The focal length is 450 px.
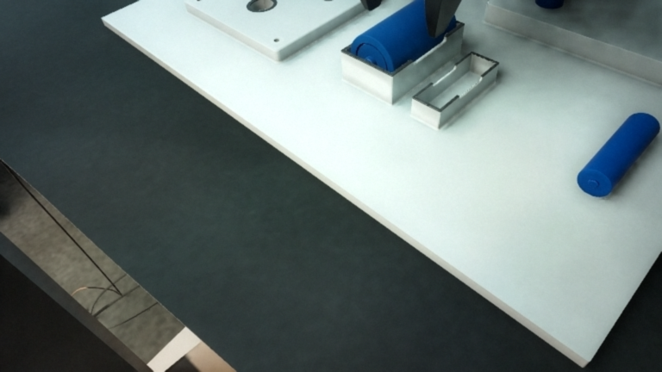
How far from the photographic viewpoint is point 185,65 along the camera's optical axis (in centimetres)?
29.8

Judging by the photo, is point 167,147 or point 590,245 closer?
point 590,245

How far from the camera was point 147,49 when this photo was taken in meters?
0.316

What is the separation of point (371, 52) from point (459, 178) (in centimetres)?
8.7

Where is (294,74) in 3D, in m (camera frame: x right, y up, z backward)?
(-0.023, 0.069, -0.282)

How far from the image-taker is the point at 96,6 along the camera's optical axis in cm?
37.9

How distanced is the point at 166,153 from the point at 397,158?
128 mm

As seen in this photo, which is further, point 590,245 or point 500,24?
point 500,24

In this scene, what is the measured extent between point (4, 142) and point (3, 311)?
0.472 ft

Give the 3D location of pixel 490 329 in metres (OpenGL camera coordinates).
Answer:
(0.061, -0.055, -0.174)

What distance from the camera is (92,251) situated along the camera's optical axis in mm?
1288

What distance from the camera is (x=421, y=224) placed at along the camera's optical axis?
200mm

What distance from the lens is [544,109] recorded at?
0.795ft

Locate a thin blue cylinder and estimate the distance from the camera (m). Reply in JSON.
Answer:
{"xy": [647, 127], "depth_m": 0.208}

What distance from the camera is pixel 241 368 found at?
172mm

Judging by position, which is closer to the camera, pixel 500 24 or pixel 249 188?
pixel 249 188

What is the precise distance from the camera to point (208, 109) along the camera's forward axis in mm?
276
